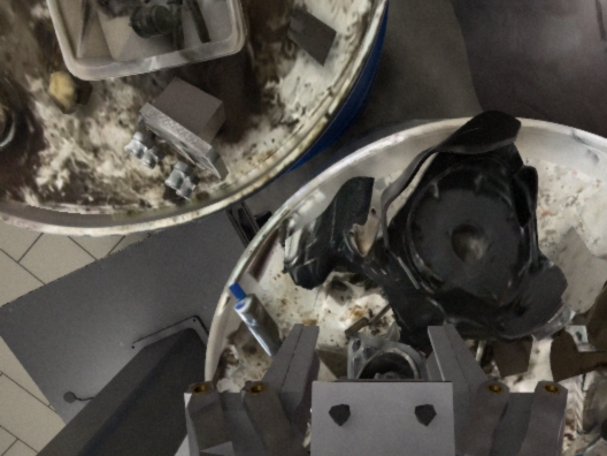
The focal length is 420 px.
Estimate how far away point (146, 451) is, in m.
0.677
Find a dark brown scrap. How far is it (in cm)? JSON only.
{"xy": [566, 356], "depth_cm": 46.3}
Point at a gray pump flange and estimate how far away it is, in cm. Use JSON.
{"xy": [198, 116], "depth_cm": 35.6}
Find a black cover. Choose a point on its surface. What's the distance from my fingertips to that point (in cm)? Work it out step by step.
Where the fingertips would meet: at (373, 342), depth: about 21.2 cm
Black cover: at (452, 218), depth: about 35.7 cm
Ahead = object depth - fingertip depth = 35.7 - 21.2 = 14.5 cm
Right of the fingertips: about 6.9 cm
Down from the fingertips: about -6.6 cm
Distance = sqrt(ahead^2 + right^2 + down^2) = sqrt(14.5^2 + 6.9^2 + (-6.6)^2) = 17.4 cm
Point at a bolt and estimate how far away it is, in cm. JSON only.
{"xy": [179, 42], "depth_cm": 37.5}
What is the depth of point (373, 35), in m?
0.374
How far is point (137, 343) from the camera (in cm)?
94.8
